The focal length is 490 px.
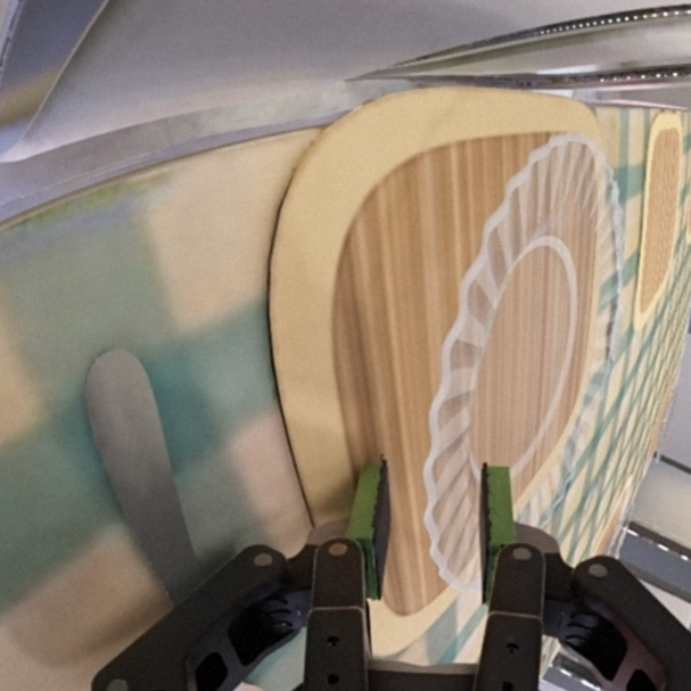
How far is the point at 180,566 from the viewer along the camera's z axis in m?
0.108

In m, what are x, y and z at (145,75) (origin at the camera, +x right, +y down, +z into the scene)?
(-0.100, -0.128, 0.202)

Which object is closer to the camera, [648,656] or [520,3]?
[648,656]

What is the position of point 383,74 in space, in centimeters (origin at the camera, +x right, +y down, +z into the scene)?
(3.5, -33.8, 55.4)

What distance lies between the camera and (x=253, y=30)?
0.186 metres

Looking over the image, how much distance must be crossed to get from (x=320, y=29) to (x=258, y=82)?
0.111 m

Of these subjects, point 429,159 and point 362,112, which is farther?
point 429,159

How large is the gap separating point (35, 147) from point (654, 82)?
876 millimetres

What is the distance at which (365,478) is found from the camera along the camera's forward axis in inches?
5.78

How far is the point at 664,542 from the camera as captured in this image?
3.132ft

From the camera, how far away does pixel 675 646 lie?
7.0 centimetres

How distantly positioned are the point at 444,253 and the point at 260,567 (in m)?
0.115

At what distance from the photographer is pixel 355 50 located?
27.2 cm

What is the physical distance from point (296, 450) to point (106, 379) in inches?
2.31

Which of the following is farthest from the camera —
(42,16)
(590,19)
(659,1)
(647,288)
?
(647,288)

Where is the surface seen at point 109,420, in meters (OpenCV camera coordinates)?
(-0.048, 0.014, 0.092)

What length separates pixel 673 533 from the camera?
96.2 cm

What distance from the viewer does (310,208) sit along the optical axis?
0.388 feet

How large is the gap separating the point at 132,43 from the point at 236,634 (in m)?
0.200

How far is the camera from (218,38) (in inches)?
7.20

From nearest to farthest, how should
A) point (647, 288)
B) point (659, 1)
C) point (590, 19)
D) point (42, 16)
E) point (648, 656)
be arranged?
point (648, 656) < point (42, 16) < point (659, 1) < point (590, 19) < point (647, 288)

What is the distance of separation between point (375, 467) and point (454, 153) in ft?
0.352

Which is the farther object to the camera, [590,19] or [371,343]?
[590,19]
